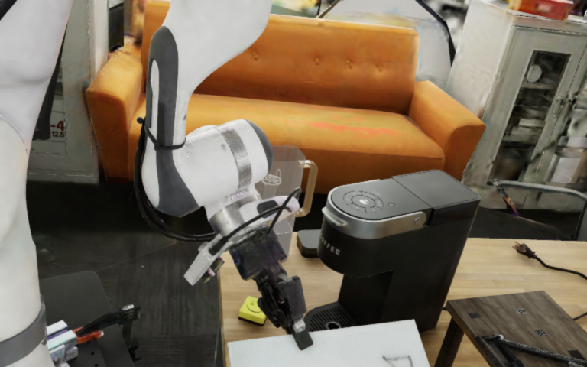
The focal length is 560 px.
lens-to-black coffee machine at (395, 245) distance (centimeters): 93.8
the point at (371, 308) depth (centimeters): 104.3
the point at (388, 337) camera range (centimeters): 85.1
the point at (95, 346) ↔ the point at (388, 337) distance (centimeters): 45.2
